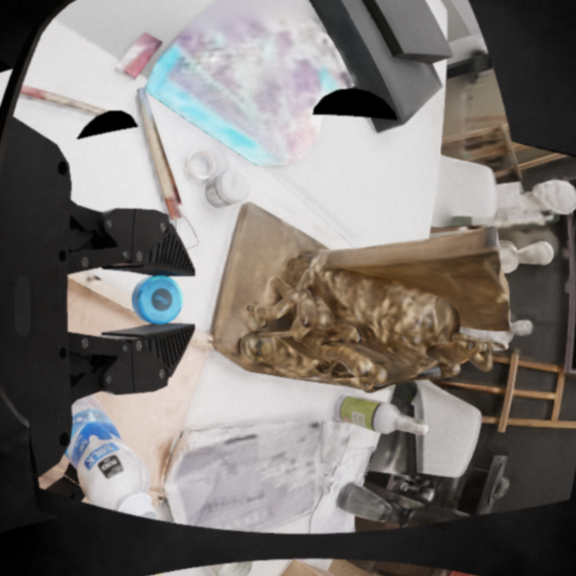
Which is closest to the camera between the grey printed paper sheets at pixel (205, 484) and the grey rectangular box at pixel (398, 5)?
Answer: The grey printed paper sheets
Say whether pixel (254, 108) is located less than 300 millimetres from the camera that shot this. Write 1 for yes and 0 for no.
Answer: 0
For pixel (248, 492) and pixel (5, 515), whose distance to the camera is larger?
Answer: Pixel (248, 492)
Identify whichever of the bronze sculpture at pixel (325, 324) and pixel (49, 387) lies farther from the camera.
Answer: The bronze sculpture at pixel (325, 324)
